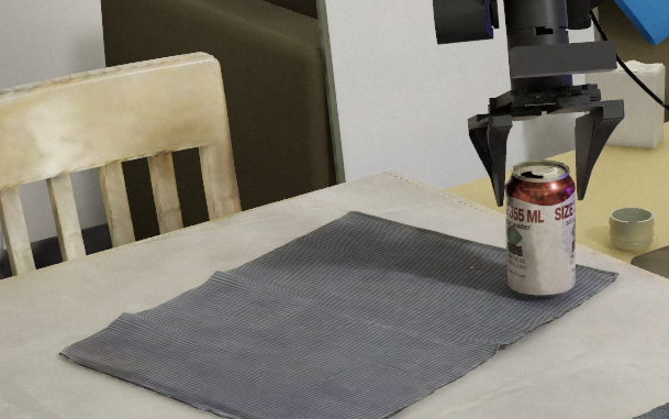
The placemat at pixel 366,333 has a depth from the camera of 1.84 m.
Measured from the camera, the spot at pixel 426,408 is 1.70 m away.
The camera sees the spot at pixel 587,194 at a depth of 3.05 m.
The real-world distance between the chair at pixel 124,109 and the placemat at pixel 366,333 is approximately 0.50 m.
